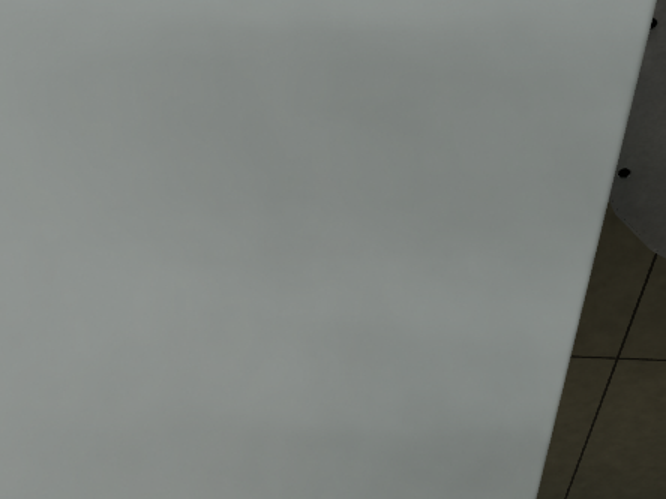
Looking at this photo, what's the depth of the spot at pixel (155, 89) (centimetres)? Maybe 21.2 cm.
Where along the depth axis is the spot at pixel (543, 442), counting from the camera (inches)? It's roughly 11.8 in from the lens.
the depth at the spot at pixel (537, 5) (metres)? 0.195 m from the camera.
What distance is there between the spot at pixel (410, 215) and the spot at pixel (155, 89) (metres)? I'd say 0.061 m.
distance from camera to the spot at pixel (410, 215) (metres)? Somewhere near 0.236 m.
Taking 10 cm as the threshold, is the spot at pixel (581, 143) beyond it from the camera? Yes
